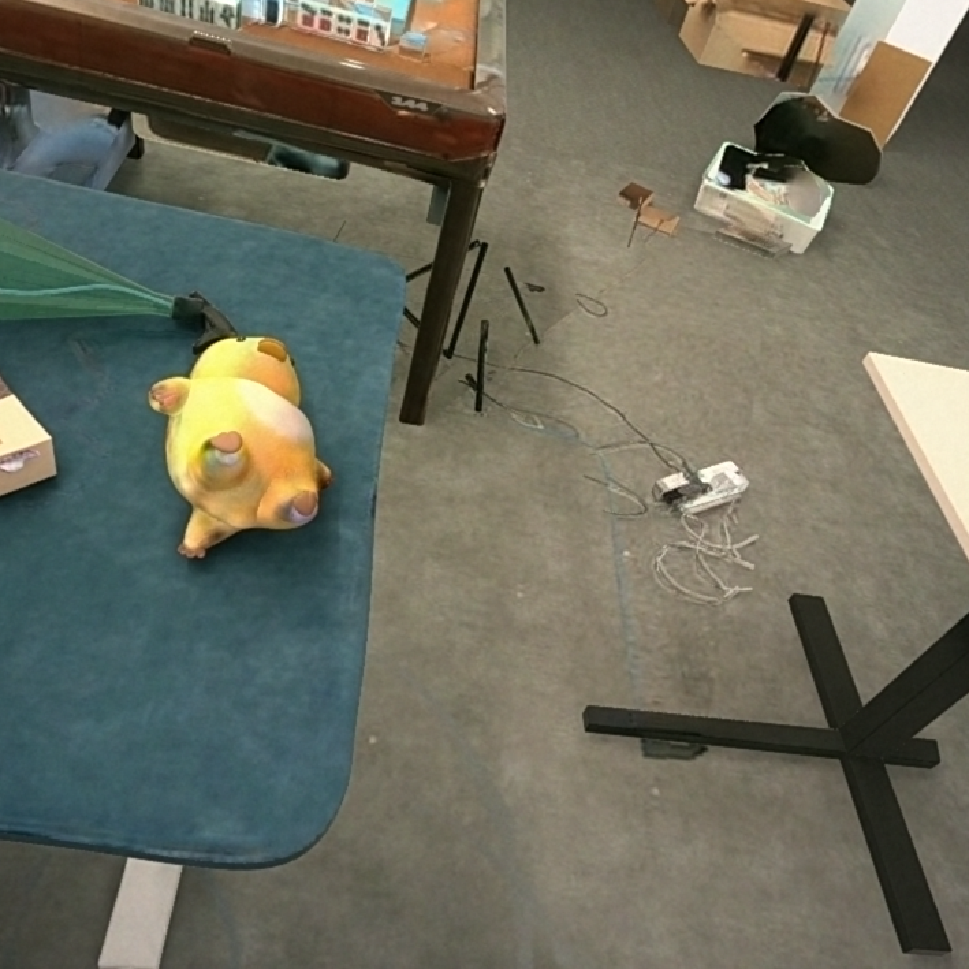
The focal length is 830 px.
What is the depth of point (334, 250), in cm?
99.5
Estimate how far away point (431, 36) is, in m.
1.578
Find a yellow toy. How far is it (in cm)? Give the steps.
Pixel: (230, 473)
Edge pixels: (168, 462), (307, 418)
Apparent size = √((307 - 168)² + (462 - 418)²) = 146 px
True size ≈ 11.0 cm
Depth = focal length · true size / apparent size = 830 · 11.0 / 146 = 62.5 cm
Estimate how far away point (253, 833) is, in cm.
51.7
